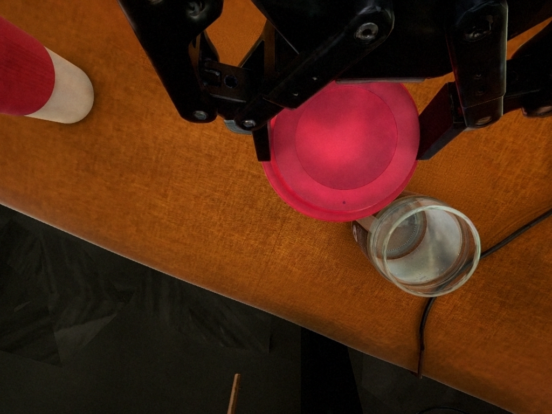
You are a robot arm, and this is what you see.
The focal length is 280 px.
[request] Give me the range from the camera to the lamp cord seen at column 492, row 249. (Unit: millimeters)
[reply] 312
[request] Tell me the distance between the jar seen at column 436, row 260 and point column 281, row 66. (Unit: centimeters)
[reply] 26.6
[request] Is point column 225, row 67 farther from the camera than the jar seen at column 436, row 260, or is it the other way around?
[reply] jar seen at column 436, row 260
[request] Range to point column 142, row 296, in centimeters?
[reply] 88.0
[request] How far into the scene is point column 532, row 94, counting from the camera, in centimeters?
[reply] 10.2
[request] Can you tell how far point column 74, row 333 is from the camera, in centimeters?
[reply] 92.7
